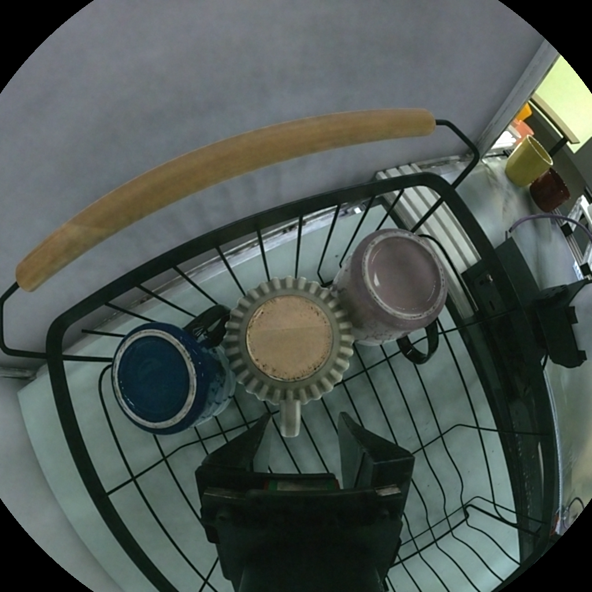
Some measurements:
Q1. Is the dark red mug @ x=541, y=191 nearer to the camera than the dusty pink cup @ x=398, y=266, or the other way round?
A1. The nearer one is the dusty pink cup.

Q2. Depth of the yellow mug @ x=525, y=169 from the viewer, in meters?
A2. The yellow mug @ x=525, y=169 sits about 0.310 m away.

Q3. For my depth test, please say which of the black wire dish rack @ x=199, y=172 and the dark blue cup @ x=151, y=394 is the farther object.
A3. Farther: the dark blue cup

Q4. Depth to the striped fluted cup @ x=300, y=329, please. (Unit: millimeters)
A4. That's 164 mm.

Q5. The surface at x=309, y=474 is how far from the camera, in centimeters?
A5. Approximately 8.4 cm.

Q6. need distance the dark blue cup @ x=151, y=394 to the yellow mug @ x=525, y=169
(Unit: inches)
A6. Somewhere around 27.4 in.

